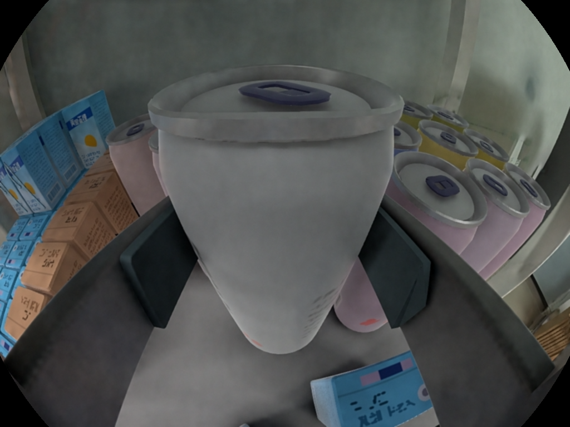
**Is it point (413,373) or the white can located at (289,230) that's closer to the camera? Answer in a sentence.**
Between point (413,373) and the white can located at (289,230), the one more in the foreground is the white can located at (289,230).

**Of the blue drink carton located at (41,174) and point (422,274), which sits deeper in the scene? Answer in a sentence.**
Of the pair the blue drink carton located at (41,174) and point (422,274), the one farther out is the blue drink carton located at (41,174).

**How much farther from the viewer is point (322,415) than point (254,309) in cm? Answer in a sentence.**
The front-to-back separation from point (254,309) back to point (322,415) is 3.8 cm.

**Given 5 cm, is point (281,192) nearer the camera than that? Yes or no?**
yes

